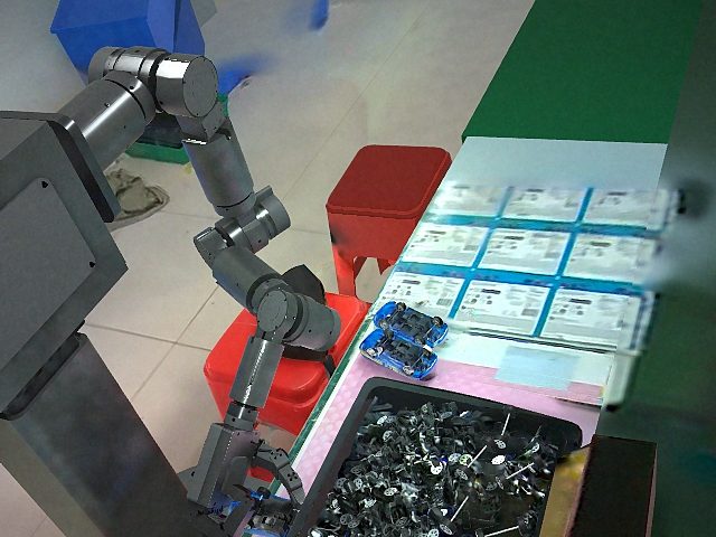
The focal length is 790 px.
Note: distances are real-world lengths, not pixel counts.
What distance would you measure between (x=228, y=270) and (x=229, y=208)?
0.103 m

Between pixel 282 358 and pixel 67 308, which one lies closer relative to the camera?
pixel 67 308

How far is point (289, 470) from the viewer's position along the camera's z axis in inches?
43.12

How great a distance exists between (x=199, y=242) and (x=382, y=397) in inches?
15.08

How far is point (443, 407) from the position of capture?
3.500 ft

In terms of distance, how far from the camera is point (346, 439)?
3.539 feet

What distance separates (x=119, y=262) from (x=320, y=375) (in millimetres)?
684

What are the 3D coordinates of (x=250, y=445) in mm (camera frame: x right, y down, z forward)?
(-147, 242, 1081)

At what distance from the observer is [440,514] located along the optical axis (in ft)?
3.029

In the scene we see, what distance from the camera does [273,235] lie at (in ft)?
4.285

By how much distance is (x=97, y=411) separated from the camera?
1.026 metres

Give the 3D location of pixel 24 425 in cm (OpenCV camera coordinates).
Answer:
(-39.1, 18.4, 92.8)

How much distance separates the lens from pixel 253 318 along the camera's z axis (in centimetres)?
177.4

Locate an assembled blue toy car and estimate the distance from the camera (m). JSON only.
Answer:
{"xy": [421, 323], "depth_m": 1.296}

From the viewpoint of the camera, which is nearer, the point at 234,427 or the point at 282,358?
the point at 234,427

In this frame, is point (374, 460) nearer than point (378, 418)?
Yes

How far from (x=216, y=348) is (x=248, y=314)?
11.0 cm

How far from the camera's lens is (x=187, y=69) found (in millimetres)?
1058
